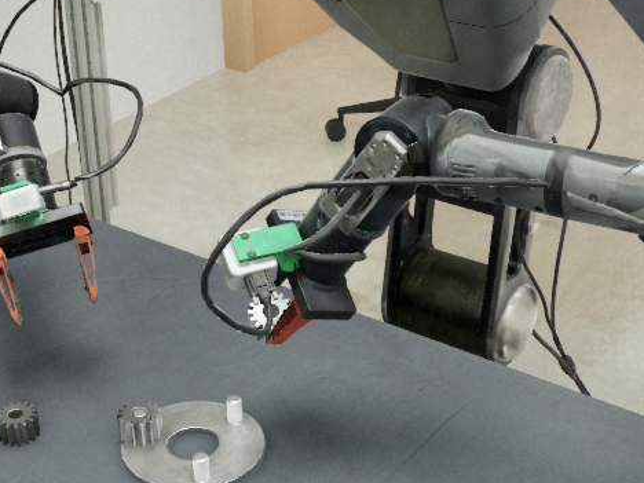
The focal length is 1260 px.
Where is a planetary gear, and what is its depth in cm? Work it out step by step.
Location: (131, 434)
Opposite edges: (118, 422), (162, 422)
Size in the image = 162 - 118 = 44 px
Physical size ≈ 4.2 cm
Distance = focal length × physical size / size in the image = 1260 × 4.2 / 44 = 120.3 cm
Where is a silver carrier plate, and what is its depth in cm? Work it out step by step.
Location: (240, 441)
Opposite edges: (122, 458), (263, 438)
Size in the image = √((263 - 122)² + (458 - 438)²) = 142 px
Physical size ≈ 13.6 cm
Distance = focal length × physical size / size in the image = 1260 × 13.6 / 142 = 120.7 cm
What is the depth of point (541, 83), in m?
1.48
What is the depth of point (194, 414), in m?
1.24
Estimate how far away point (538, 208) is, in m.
0.91
